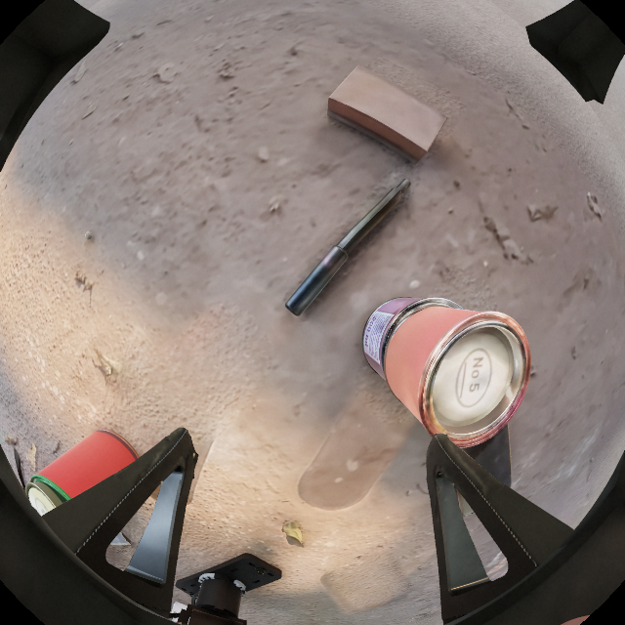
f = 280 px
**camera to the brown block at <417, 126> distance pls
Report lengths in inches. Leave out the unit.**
8.3

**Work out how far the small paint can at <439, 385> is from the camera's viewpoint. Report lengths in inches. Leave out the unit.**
5.5

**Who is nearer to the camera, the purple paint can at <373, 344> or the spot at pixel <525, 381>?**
spot at pixel <525, 381>

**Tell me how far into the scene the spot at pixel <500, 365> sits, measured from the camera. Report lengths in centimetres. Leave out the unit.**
13.9

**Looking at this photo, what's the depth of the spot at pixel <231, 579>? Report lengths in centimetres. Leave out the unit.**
26.9

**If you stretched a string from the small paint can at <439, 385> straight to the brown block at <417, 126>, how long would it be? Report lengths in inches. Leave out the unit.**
8.8

